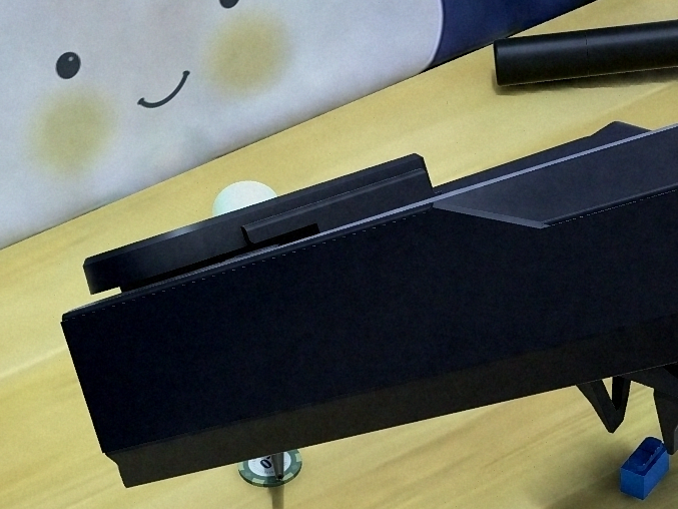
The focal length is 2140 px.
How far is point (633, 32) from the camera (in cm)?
157.9
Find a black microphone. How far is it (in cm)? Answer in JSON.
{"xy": [620, 56], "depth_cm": 158.0}
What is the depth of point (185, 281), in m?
0.900
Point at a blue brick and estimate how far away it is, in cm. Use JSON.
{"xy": [636, 485], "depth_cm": 125.7}
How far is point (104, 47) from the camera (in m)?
1.485
